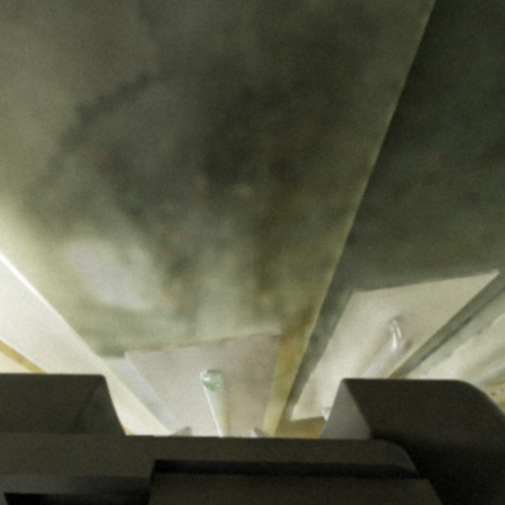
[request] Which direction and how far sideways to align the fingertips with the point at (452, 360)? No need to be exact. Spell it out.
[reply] right fourteen centimetres
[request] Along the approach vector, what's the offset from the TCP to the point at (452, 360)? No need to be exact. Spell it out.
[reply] seven centimetres
